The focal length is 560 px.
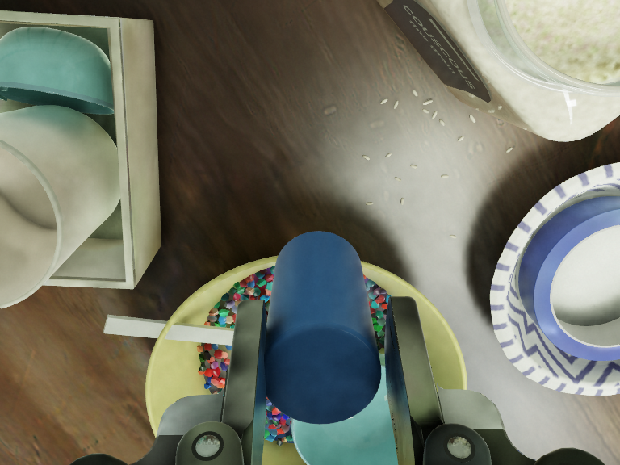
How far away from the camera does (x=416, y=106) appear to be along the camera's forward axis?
1.045 feet

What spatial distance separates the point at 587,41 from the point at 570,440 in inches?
12.46

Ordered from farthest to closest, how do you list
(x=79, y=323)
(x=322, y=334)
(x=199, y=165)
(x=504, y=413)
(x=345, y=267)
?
(x=504, y=413) → (x=79, y=323) → (x=199, y=165) → (x=345, y=267) → (x=322, y=334)

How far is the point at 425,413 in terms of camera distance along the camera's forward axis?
4.28 inches

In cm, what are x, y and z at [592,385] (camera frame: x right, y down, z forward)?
(17.6, 9.5, 34.5)

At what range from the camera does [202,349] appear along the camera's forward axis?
0.34 m

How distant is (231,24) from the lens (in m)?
0.30

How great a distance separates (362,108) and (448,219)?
87 millimetres

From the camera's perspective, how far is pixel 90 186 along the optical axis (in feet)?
0.87

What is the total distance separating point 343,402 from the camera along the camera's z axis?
0.449ft

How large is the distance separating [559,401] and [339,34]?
290mm

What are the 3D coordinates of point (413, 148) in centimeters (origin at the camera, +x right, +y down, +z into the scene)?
(6.1, -5.0, 32.7)

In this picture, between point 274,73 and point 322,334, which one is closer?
point 322,334

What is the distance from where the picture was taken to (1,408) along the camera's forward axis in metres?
0.38

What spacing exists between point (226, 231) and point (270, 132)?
6.7 centimetres

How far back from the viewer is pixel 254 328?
128 mm

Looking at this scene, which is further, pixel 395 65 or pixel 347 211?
pixel 347 211
